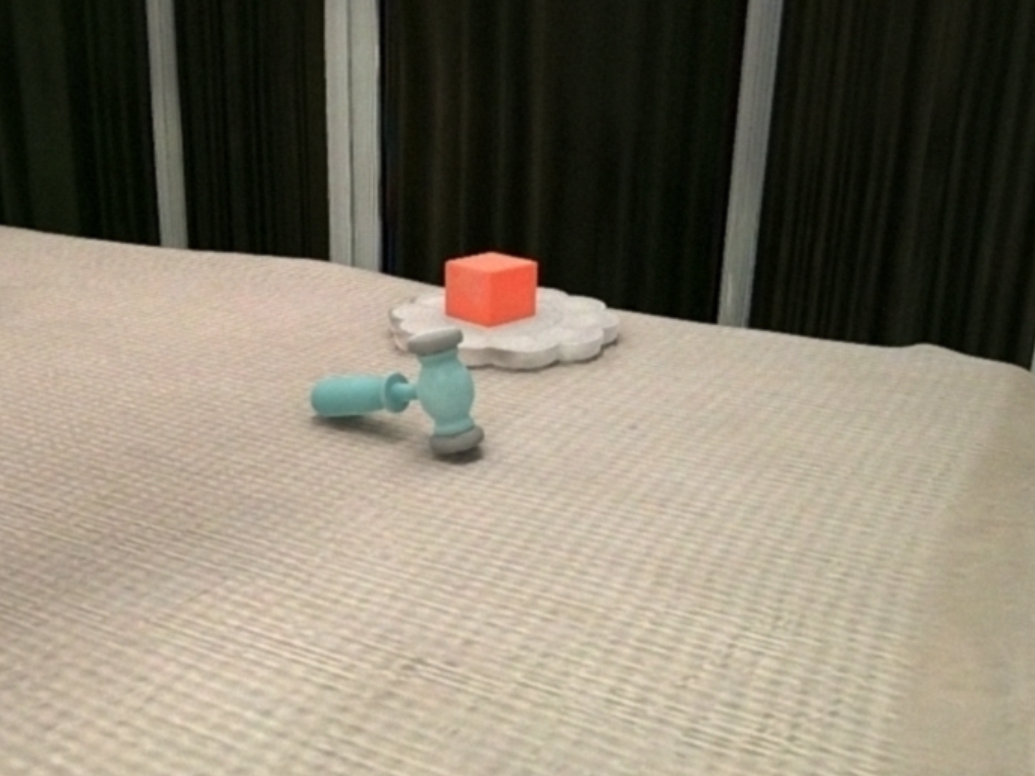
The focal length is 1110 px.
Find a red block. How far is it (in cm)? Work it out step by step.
Position in the image: (507, 283)
Edges: (445, 290), (536, 290)
Apparent size = 536 − 445 = 91 px
Physical size ≈ 7.2 cm
Distance = focal length × physical size / apparent size = 1110 × 7.2 / 91 = 87.8 cm
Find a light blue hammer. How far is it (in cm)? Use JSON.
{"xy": [444, 373], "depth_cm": 64.6}
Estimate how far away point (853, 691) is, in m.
0.446
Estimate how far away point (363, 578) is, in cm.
52.8
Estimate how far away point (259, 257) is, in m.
1.127
